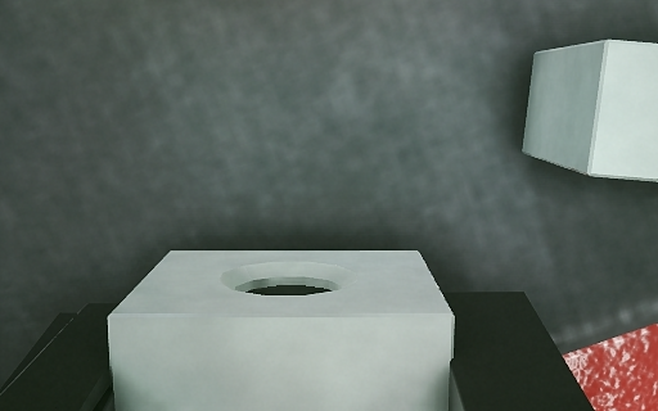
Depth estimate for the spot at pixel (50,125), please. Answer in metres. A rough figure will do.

It's roughly 0.10 m from the lens.

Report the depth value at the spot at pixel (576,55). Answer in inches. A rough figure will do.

The camera is 3 in from the spot at pixel (576,55).

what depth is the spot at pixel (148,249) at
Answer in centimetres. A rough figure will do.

10 cm from the camera.

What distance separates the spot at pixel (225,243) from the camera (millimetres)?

The spot at pixel (225,243) sits about 101 mm away.

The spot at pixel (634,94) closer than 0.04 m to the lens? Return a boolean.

False

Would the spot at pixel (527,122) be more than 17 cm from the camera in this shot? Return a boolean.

False

